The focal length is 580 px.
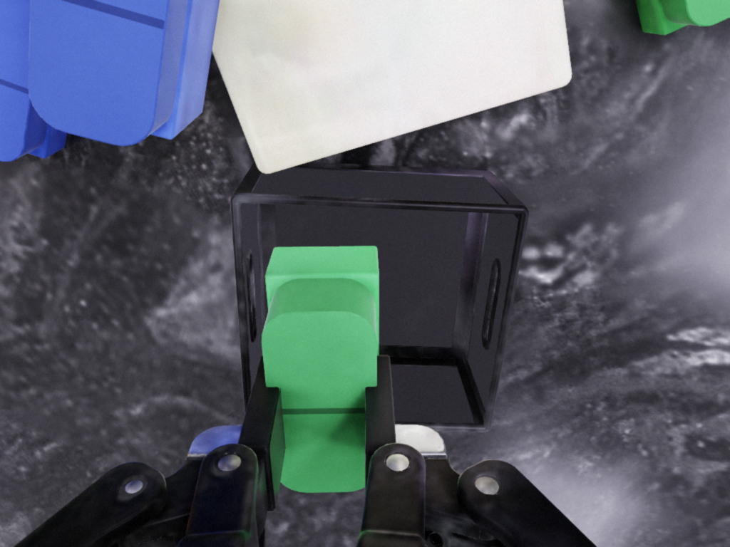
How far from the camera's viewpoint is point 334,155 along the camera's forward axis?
0.261 meters

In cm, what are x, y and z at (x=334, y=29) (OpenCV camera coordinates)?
(-1.0, -7.7, 18.3)

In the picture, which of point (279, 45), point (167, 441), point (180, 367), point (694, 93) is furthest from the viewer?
point (167, 441)

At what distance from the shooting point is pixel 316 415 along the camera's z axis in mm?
154

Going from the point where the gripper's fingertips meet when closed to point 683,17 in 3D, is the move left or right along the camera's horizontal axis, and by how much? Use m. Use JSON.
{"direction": "right", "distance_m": 0.126}

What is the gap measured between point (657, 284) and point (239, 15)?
0.236m

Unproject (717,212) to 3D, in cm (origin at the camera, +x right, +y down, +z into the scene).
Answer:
(16.9, -2.9, 27.9)

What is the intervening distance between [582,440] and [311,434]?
0.237 meters

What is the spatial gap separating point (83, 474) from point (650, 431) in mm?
331

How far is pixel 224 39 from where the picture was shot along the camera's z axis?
0.183 m

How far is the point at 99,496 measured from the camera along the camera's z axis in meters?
0.115

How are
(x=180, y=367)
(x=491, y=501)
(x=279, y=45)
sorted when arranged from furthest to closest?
(x=180, y=367), (x=279, y=45), (x=491, y=501)

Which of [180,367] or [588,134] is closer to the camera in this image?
[588,134]

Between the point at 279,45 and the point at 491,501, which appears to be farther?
the point at 279,45

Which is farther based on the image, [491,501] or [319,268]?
[319,268]

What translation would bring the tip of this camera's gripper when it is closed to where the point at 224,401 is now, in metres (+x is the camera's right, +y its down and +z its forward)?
(-0.066, 0.038, 0.151)

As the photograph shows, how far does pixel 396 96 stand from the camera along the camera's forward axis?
193 millimetres

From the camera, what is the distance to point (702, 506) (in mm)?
367

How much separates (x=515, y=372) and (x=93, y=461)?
0.245m

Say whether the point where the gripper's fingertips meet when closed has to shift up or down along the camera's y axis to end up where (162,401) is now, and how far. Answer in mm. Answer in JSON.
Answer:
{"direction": "down", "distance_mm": 38}

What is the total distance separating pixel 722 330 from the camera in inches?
12.16

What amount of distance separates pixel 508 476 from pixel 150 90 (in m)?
0.118

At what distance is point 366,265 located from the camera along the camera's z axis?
16.1 cm

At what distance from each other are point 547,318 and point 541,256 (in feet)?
0.121

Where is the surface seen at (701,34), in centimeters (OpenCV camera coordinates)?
(14.1, -10.0, 24.3)

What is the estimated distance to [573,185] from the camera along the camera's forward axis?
271 mm

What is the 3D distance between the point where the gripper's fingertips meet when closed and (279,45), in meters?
0.107
